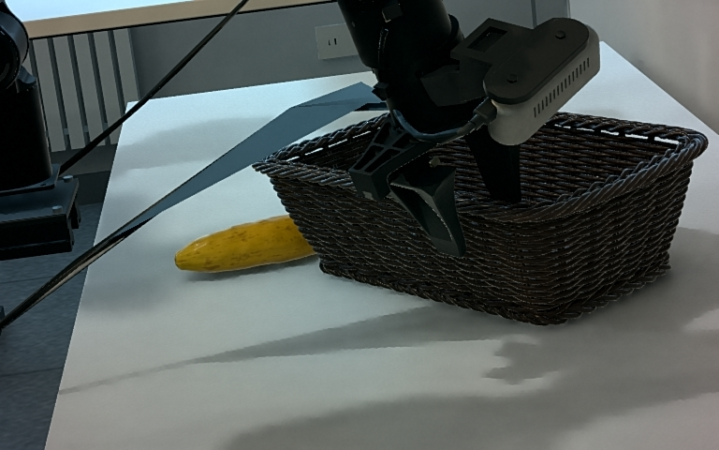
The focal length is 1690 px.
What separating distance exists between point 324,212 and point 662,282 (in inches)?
9.41

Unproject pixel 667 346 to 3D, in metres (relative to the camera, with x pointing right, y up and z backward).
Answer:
(0.189, -0.074, -1.035)

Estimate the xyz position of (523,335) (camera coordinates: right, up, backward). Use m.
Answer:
(0.105, -0.071, -1.081)

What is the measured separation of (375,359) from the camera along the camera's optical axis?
1070mm

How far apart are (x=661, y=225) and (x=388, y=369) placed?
0.724ft

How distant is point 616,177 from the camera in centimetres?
108.0

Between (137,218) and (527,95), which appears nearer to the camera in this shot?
(527,95)

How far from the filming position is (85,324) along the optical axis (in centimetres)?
119.7

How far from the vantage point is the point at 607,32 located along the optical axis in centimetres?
205.6

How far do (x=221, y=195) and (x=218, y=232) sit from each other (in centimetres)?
22.3

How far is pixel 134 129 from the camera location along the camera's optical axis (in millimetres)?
1775

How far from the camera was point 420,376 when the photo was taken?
103.4 cm

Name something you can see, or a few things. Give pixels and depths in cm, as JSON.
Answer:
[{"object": "yellow banana", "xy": [246, 240], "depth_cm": 126.0}]

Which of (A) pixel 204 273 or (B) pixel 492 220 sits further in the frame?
(A) pixel 204 273

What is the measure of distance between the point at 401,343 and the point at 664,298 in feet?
0.585

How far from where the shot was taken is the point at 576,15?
224.0 centimetres

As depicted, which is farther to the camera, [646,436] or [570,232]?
[570,232]

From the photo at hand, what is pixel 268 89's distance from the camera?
1892mm
